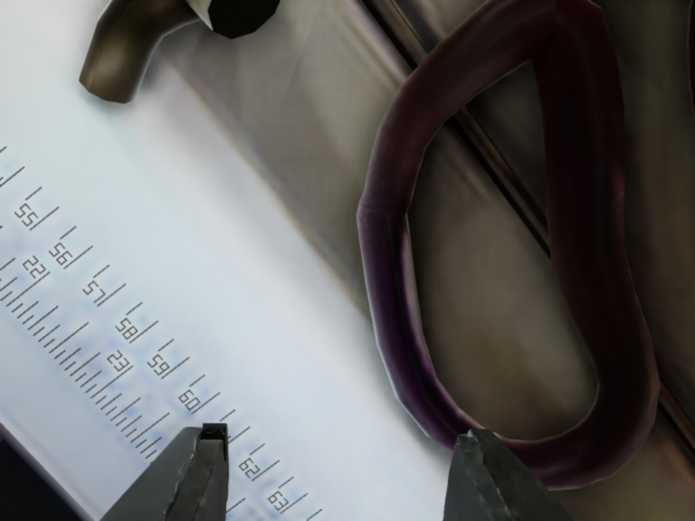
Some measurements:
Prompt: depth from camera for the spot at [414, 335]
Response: 16cm

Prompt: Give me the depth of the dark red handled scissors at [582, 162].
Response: 15cm

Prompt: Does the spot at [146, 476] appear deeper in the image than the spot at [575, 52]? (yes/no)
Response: No

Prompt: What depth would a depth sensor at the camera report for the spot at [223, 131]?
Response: 16cm

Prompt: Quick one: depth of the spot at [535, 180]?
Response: 17cm

